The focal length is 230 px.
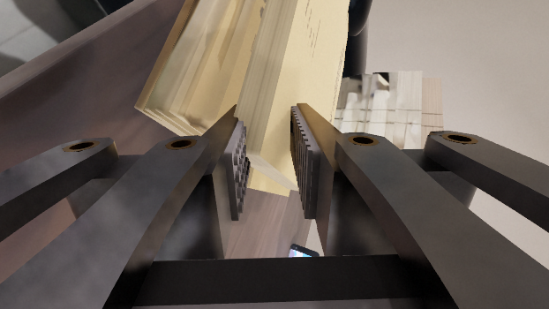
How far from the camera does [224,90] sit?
15.1 centimetres

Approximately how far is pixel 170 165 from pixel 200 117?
0.111m

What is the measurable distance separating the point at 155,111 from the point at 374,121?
0.455m

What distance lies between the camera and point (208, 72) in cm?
14.8

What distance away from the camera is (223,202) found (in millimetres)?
54

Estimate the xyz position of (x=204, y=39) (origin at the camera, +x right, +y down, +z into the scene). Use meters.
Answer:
(-0.048, -0.079, 0.155)

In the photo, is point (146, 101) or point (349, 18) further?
point (349, 18)

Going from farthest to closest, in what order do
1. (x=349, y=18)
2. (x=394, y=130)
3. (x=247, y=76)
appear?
(x=349, y=18), (x=394, y=130), (x=247, y=76)

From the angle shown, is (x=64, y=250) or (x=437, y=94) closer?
(x=64, y=250)

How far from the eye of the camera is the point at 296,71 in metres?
0.102

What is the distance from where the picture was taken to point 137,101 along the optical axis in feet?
0.484

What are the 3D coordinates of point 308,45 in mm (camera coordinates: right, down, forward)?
(18, -57, 117)

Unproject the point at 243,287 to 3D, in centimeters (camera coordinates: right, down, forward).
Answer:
(-0.3, 1.3, 2.3)

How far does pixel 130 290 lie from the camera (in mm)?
20

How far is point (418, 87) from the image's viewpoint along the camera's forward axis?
50.4 cm

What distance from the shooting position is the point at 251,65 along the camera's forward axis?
0.287 feet

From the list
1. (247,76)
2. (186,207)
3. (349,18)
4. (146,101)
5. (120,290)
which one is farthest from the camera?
(349,18)

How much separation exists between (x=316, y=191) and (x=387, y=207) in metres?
0.033

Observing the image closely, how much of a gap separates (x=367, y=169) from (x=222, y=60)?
0.465ft

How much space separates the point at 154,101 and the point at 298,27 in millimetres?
101

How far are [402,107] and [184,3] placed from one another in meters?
0.475

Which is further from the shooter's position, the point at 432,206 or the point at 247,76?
the point at 247,76

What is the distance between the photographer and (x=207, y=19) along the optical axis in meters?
0.160
